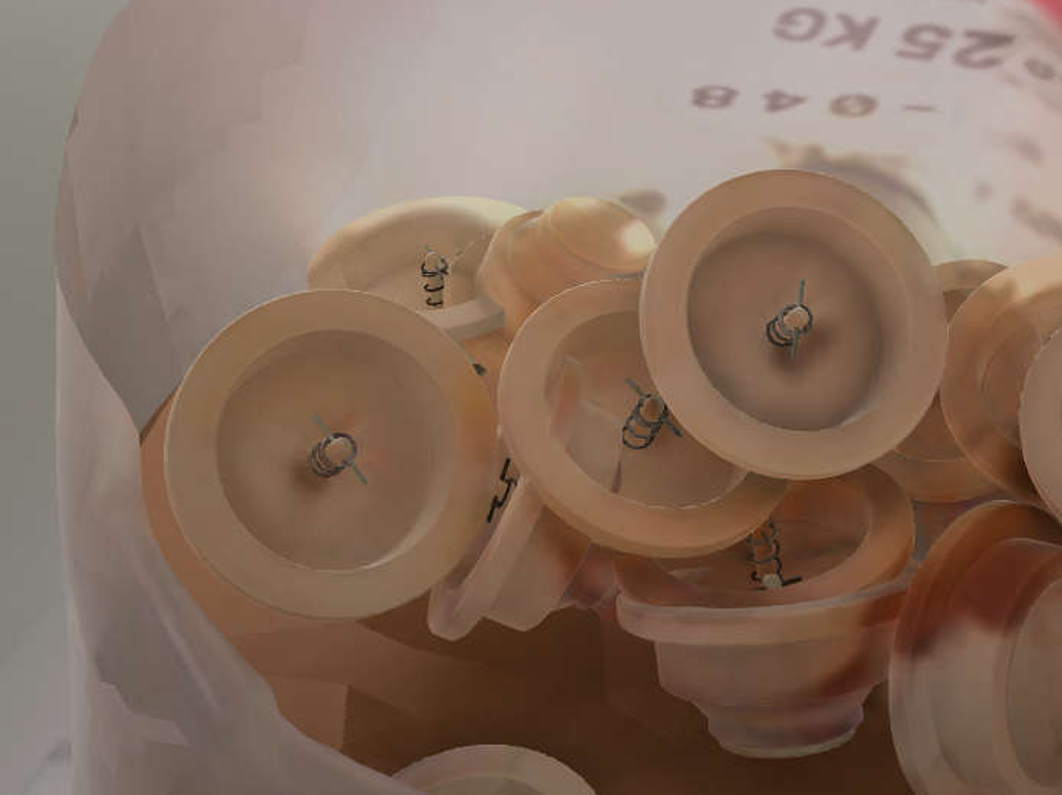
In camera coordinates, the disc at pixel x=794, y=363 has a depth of 39.3 cm.
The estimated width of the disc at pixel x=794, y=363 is 7.9 cm.
